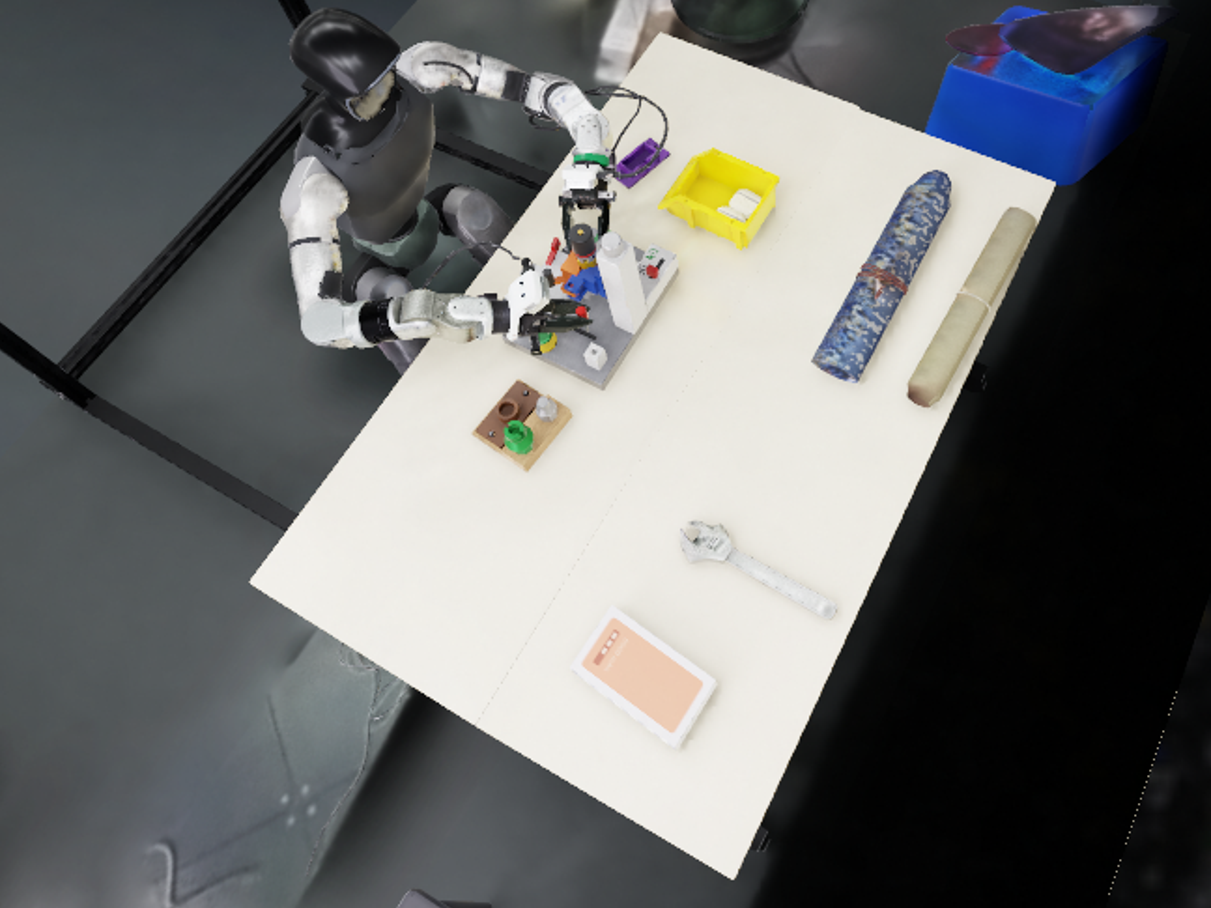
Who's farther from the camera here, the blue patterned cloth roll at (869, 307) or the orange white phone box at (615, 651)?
the blue patterned cloth roll
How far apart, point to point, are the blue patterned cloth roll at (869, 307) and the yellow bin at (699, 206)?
0.33 meters
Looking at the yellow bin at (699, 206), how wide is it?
0.17 meters
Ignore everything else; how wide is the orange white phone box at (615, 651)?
0.10 meters
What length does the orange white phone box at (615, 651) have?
0.18 meters
